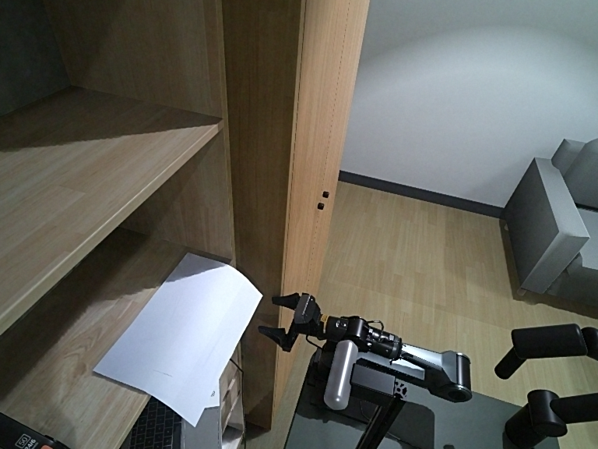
### What is the true 3D distance from the spot at [152, 437] to the white paper at [183, 335]?
(A) 1245mm
(B) 353mm
(C) 663mm
(D) 2338mm
B

### depth of the white paper at [183, 335]
(A) 669mm
(B) 313mm
(C) 147mm
A

### Give the depth of the spot at [342, 408] relative to the camera.
(A) 388mm
(B) 1550mm
(C) 775mm
(D) 194mm
A

### camera to the spot at [152, 437] distance pls
(A) 519mm
(B) 834mm
B

### The spot at [6, 370] is it farther from camera than the spot at [309, 433]?
(A) No
(B) Yes
A

### How far does the spot at [451, 305] lie from the point of view of this shot?
(A) 2188mm
(B) 1094mm
A

### How far is the spot at [457, 261] from me, looking through this camera?
(A) 4487mm
(B) 8121mm
(C) 2479mm
C

### Please tell me the depth of the spot at [390, 244] as seen from the camera.
(A) 2556mm
(B) 3803mm
A

